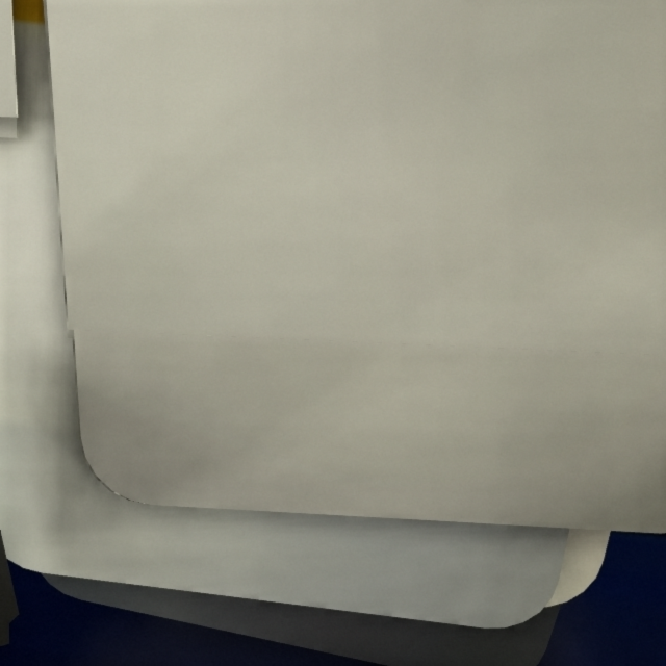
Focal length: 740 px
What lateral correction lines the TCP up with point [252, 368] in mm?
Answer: left by 12 millimeters
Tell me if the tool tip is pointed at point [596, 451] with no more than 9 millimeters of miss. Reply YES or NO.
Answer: NO
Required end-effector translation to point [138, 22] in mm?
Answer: left by 21 millimeters; up by 43 millimeters; forward by 7 millimeters
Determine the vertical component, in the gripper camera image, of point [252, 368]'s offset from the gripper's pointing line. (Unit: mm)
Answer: up by 13 millimeters
